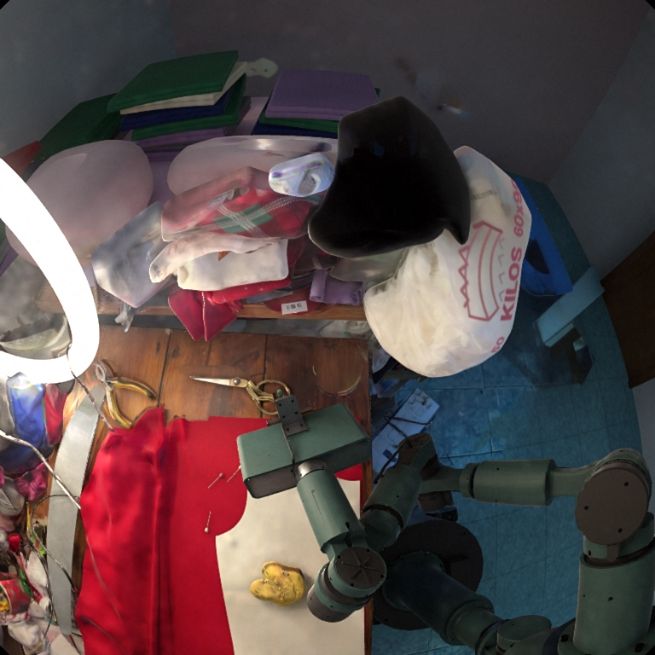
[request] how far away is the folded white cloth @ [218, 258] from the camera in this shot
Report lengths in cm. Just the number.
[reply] 39.9
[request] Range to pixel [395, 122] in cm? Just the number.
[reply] 31.2
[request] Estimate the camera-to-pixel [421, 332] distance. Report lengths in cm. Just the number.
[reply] 44.1
